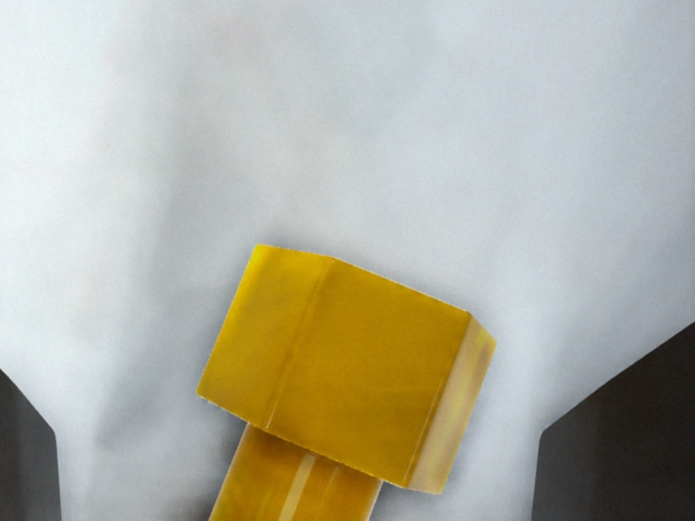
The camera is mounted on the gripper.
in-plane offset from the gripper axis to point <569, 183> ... 35 millimeters to the right, 26 millimeters up.
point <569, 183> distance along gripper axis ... 25 millimeters.
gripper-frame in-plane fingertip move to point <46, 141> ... 31 millimeters to the left, 32 millimeters up.
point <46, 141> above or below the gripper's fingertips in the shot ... Above.
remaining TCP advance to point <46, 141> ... 26 millimeters.
